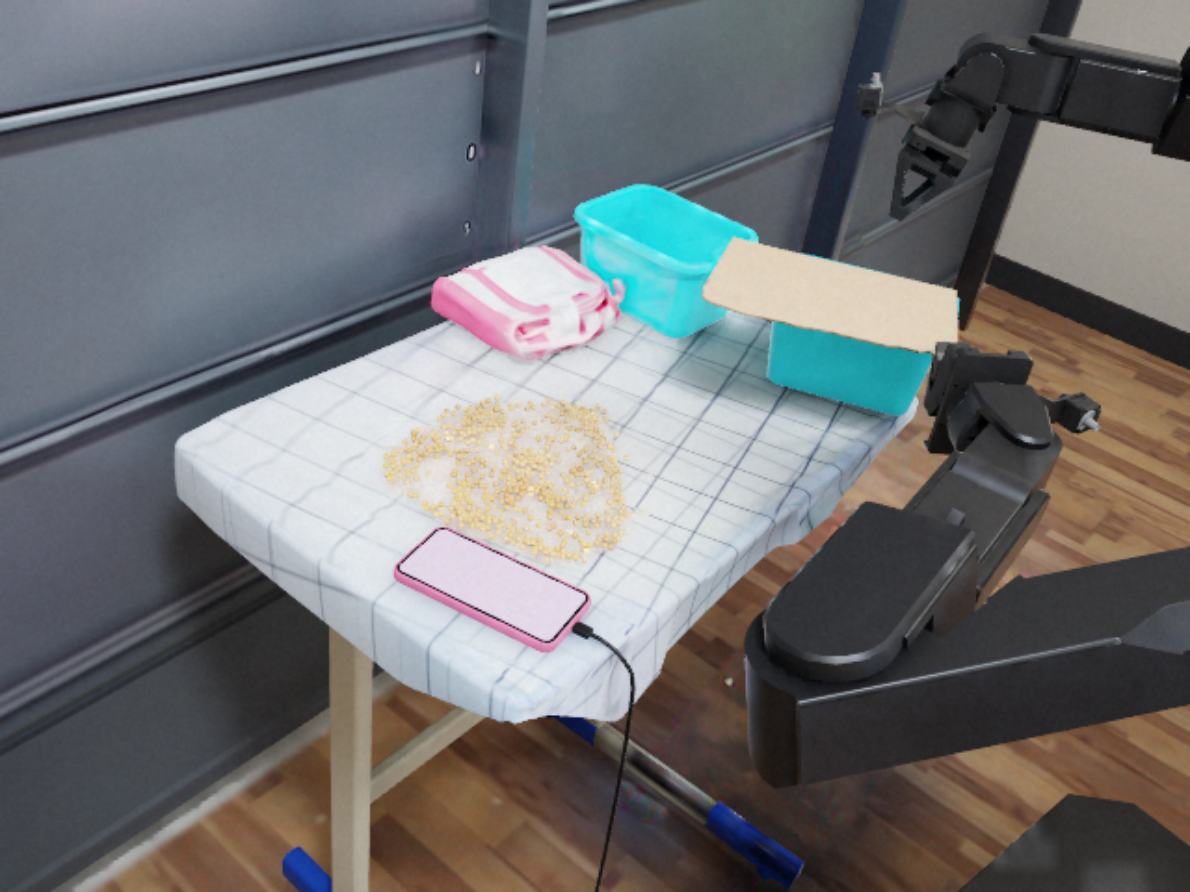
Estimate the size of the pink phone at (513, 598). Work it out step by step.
Real size ≈ 15.6 cm
Endpoints: (409, 550), (572, 626)
Size in the image = sqrt((572 - 409)^2 + (626 - 550)^2) = 180 px
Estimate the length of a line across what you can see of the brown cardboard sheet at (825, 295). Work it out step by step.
Real size ≈ 23.7 cm
Endpoints: (714, 269), (957, 328)
Size in the image = sqrt((957 - 714)^2 + (328 - 269)^2) = 250 px
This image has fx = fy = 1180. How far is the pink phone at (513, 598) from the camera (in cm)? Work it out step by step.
Depth = focal length * real size / size in the image = 1180 * 15.6 / 180 = 102.3 cm
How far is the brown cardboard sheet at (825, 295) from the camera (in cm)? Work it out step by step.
Depth = focal length * real size / size in the image = 1180 * 23.7 / 250 = 111.9 cm
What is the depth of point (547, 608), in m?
0.961
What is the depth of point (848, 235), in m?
2.402
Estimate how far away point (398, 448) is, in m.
1.114
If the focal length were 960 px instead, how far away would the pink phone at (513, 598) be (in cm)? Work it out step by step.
Depth = focal length * real size / size in the image = 960 * 15.6 / 180 = 83.2 cm
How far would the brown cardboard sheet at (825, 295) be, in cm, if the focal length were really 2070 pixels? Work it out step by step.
Depth = focal length * real size / size in the image = 2070 * 23.7 / 250 = 196.2 cm
